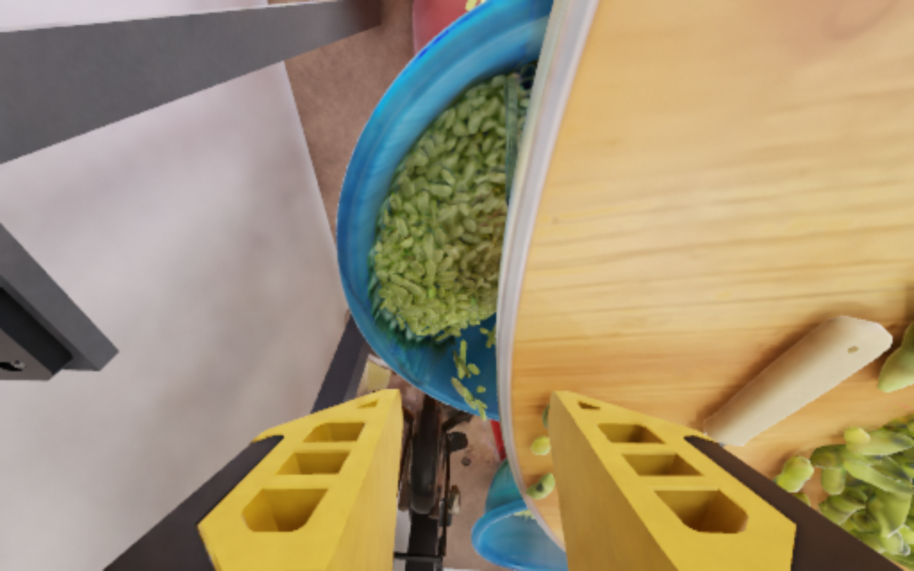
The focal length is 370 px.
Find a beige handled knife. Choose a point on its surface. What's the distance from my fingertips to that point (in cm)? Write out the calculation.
Where the fingertips would meet: at (475, 409), depth ≈ 10.6 cm
Beige handled knife: at (775, 402), depth ≈ 15.3 cm
Forward = object depth - fingertip depth = 15.3 - 10.6 = 4.7 cm
Right of the fingertips ≈ 12.8 cm
Down from the fingertips ≈ 1.3 cm
Distance = √(forward² + right² + down²) = √(4.7² + 12.8² + 1.3²) = 13.7 cm
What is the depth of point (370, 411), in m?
0.09
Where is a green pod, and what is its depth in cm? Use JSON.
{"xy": [895, 372], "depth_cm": 14.5}
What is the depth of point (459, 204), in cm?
33.5
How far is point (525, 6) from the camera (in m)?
0.18
